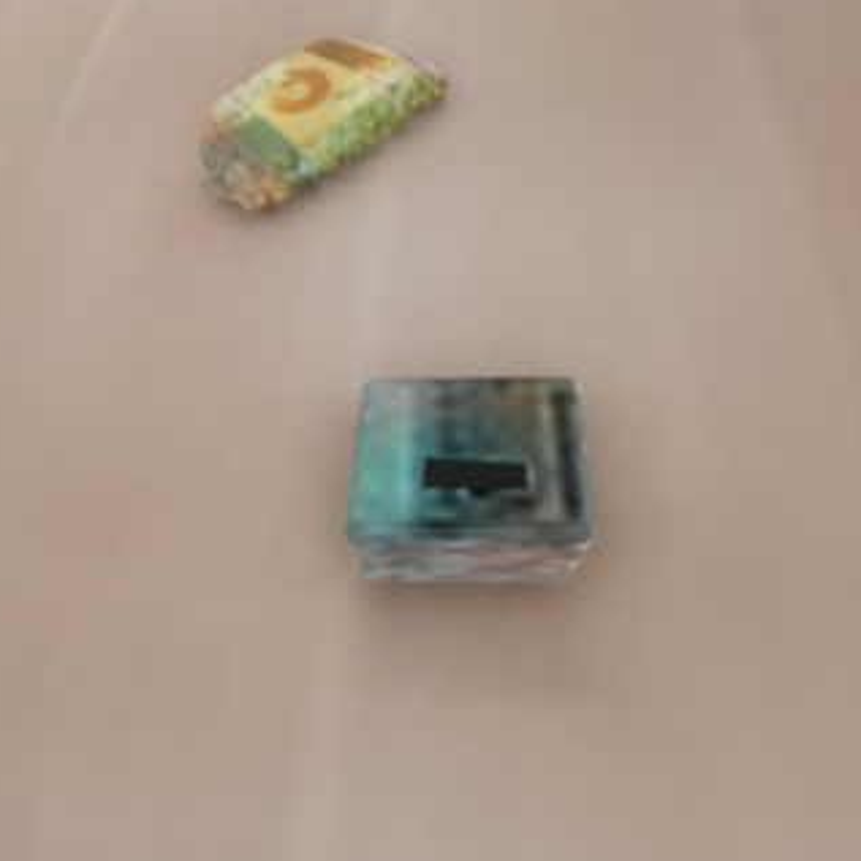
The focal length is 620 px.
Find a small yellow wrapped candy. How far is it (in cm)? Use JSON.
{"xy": [259, 118], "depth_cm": 14.5}
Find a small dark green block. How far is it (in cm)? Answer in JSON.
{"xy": [473, 438], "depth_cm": 8.8}
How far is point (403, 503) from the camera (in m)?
0.085
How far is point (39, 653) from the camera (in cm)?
10.2
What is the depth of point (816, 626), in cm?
9.0
